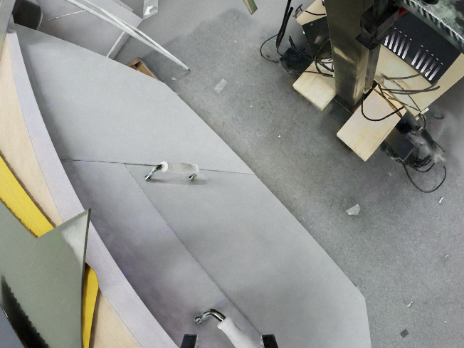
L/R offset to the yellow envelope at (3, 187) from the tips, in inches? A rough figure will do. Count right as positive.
-11

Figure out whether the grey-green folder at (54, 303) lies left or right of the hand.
left

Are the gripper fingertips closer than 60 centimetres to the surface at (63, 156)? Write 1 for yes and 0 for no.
1

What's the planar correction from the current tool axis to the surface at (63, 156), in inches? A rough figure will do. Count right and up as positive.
[-8, 5]

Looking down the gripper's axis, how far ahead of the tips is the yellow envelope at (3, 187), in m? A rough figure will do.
0.11

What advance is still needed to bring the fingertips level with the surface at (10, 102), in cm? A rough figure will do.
14

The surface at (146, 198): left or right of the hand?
left

